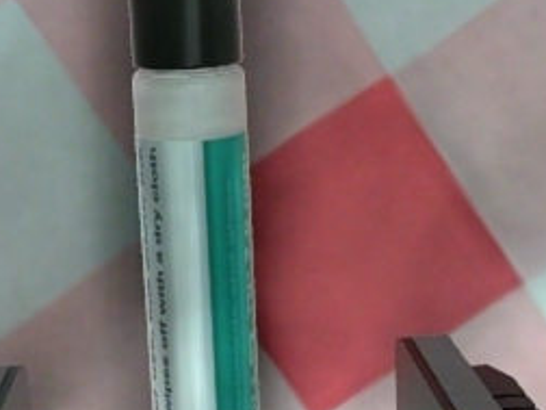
The estimated distance from the white marker located at (200, 163) to point (443, 18) is 4.4 centimeters.
Looking through the camera, point (107, 92) is about 16.6 centimeters away.
From the camera's viewpoint, the farther of point (516, 326) and the white marker located at (200, 163) is point (516, 326).
